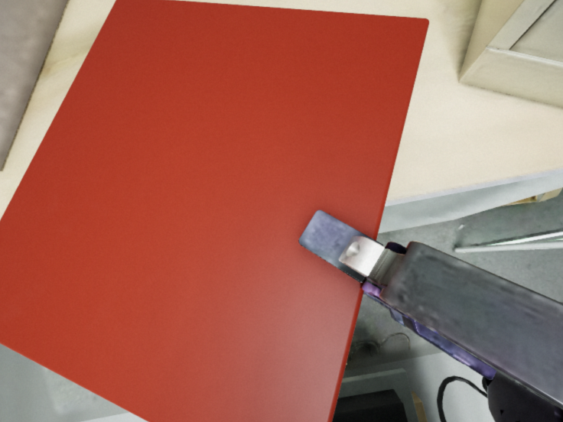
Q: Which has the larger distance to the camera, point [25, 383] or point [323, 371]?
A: Point [25, 383]
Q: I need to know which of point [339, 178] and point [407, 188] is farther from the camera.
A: Point [407, 188]
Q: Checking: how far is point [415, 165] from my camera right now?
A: About 221 mm
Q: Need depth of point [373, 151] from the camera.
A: About 150 mm
